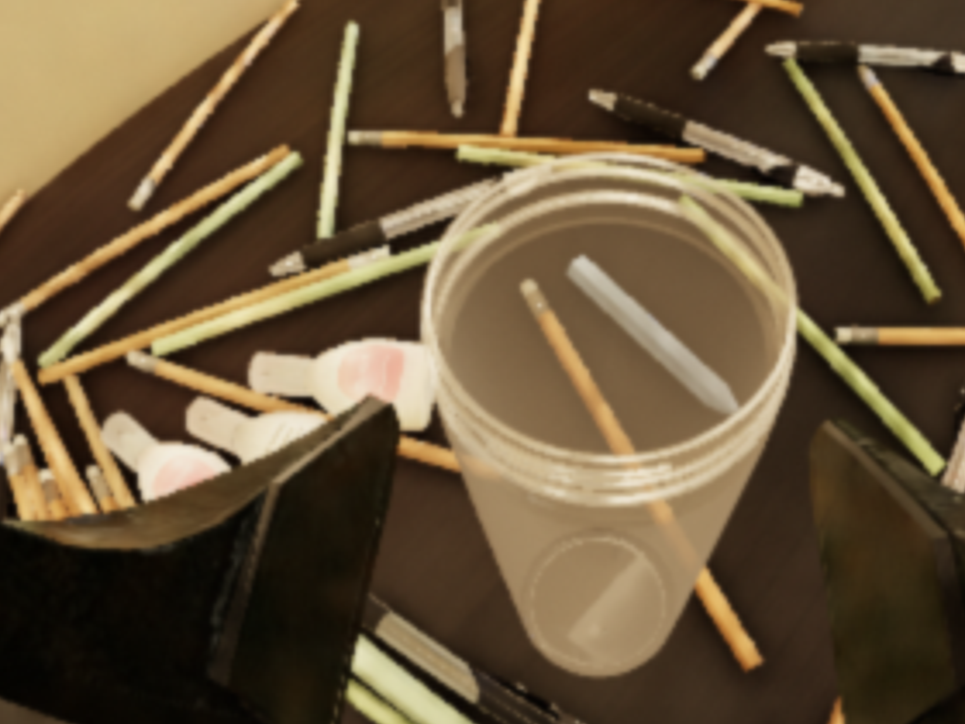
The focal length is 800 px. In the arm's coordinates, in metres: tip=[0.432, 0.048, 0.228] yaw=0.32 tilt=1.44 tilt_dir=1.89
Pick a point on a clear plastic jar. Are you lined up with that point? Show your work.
Clear plastic jar: at (642, 267)
Going straight down, the gripper lands at: (596, 596)
Error right in the picture ≈ 0.007 m
Error up in the picture ≈ 0.025 m
Picture right, in the arm's axes = (cos(yaw), sin(yaw)) = (cos(0.32), sin(0.32)) = (0.949, 0.315)
Picture up, in the arm's axes = (-sin(yaw), cos(yaw)) = (-0.315, 0.949)
Move = error right × picture right + error up × picture up = 0.007 × (0.949, 0.315) + 0.025 × (-0.315, 0.949) = (-0.001, 0.026) m
Target = tip + move = (0.432, 0.048) + (-0.001, 0.026) = (0.431, 0.074) m
Length of the move = √((-0.001)² + 0.026²) = 0.026 m
Lined up (within 0.02 m)? 0.026 ≥ 0.02, so no
